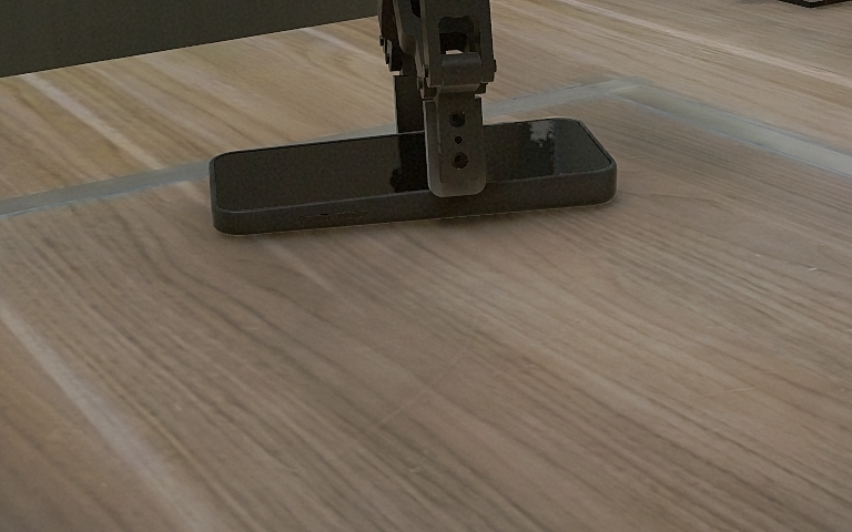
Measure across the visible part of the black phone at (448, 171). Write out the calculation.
True size ≈ 16.6 cm
Edges: (209, 192), (612, 157)
Size in pixels = √((612 - 209)² + (192 - 157)²) = 405 px
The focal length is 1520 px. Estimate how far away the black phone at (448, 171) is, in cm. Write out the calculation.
Distance = focal length × true size / size in pixels = 1520 × 16.6 / 405 = 62.3 cm
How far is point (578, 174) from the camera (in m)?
0.611
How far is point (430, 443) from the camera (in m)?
0.441
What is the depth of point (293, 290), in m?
0.550
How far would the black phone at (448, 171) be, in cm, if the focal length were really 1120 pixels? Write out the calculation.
Distance = focal length × true size / size in pixels = 1120 × 16.6 / 405 = 45.9 cm
